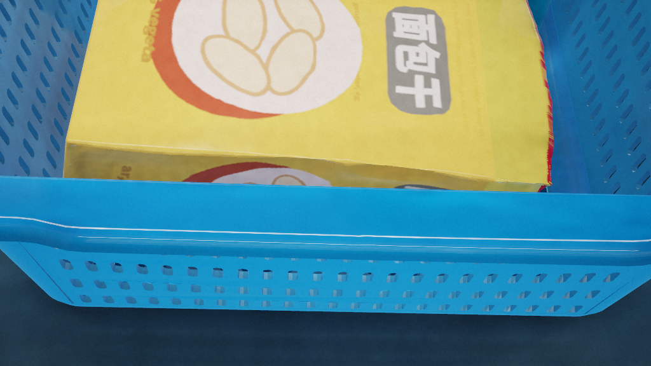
distance from camera to the spot at x=486, y=173 - 290 mm
camera range to the spot at x=158, y=135 - 282 mm
distance from camera to the spot at x=637, y=97 - 329 mm
